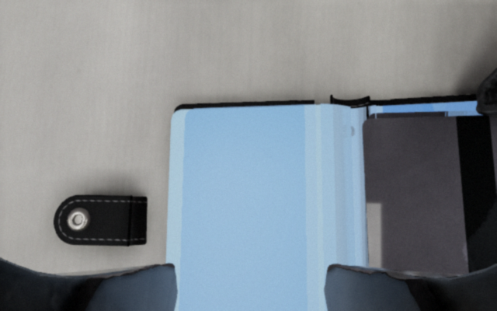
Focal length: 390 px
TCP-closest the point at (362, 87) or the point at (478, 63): point at (362, 87)
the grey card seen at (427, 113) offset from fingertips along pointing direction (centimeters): 5.9
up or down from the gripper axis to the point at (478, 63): up
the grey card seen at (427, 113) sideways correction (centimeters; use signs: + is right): 7.3
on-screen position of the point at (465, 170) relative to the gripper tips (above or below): above
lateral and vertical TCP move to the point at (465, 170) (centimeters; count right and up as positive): 8.4, 0.7
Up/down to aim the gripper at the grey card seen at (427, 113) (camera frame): up
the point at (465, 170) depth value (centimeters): 15.1
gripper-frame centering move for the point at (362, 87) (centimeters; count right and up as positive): 5.0, 2.9
